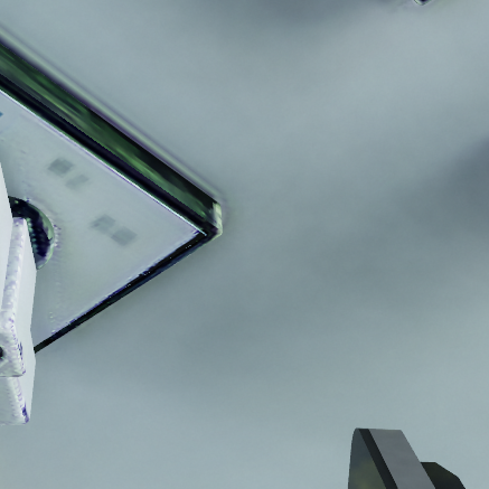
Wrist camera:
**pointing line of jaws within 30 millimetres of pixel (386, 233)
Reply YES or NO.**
NO

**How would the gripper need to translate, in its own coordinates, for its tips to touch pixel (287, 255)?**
To get to pixel (287, 255): 21 millimetres right, 31 millimetres up and 26 millimetres forward.

